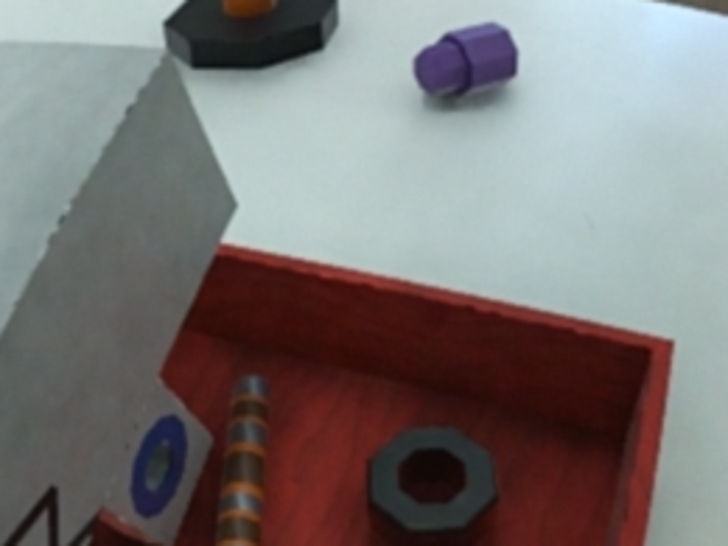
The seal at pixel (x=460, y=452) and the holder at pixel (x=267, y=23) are 22.4 centimeters apart.
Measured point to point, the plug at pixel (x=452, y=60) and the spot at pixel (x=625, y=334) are 15.6 centimeters apart.
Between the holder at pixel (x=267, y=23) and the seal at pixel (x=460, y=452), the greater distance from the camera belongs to the holder.
